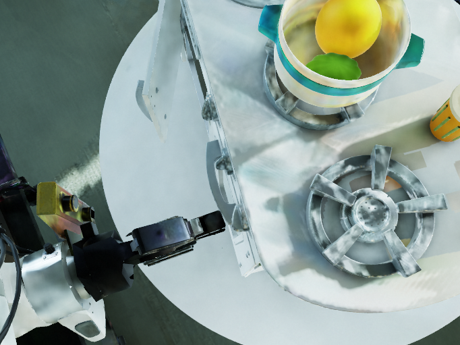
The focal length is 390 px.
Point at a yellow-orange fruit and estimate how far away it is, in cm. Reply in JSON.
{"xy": [352, 9], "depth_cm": 36.6}
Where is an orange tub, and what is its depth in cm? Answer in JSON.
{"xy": [449, 125], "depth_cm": 40.1}
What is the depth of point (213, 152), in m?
0.560
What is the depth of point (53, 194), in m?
0.426
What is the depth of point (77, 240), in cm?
47.6
